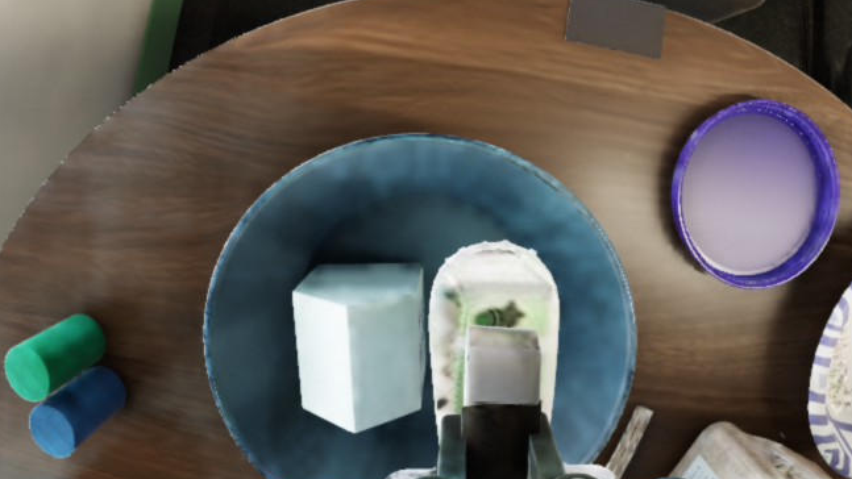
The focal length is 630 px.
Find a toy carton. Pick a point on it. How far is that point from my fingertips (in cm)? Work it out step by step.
Where the fingertips would meet: pixel (494, 444), depth ~ 17.2 cm
Toy carton: pixel (340, 309), depth ~ 22.3 cm
Ahead = object depth - fingertip depth = 22.3 - 17.2 = 5.1 cm
Right of the fingertips ~ -5.3 cm
Down from the fingertips ~ -3.3 cm
Total distance = sqrt(ahead**2 + right**2 + down**2) = sqrt(5.1**2 + (-5.3)**2 + (-3.3)**2) = 8.1 cm
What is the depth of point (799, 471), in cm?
27.5
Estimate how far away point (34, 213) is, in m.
0.291
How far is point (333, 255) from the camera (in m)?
0.294
